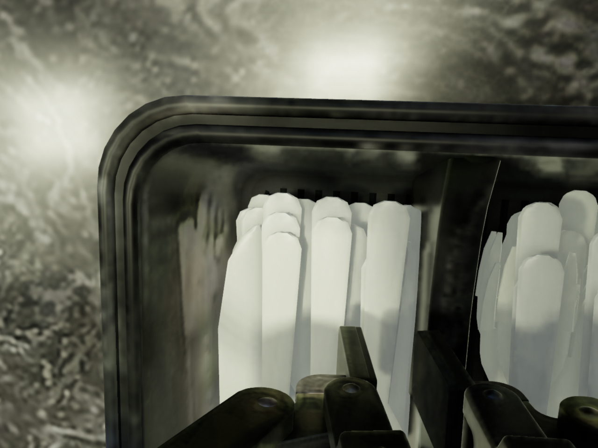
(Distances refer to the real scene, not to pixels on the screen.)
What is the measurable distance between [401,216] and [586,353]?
0.071 meters

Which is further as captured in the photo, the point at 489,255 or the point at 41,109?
the point at 41,109

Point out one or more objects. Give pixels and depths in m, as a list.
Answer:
- disposable utensil [530, 299]: 0.161 m

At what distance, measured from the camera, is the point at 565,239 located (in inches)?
7.05

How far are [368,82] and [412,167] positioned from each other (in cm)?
5.2

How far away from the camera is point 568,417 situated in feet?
0.372

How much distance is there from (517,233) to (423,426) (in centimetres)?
7.1

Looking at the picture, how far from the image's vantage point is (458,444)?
0.432 feet

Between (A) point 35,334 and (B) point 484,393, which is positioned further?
(A) point 35,334

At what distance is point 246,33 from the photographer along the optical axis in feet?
0.697

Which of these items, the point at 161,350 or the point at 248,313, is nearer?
the point at 161,350

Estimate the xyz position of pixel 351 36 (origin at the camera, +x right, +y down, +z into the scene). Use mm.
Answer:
(20, -71, 207)

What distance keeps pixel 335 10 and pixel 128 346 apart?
14.0 cm

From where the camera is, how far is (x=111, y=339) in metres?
0.157

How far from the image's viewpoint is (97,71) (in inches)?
8.82

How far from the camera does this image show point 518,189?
202 mm

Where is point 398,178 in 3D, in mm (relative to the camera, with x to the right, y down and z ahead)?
(37, -17, 205)

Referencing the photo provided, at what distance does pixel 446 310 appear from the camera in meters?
0.174
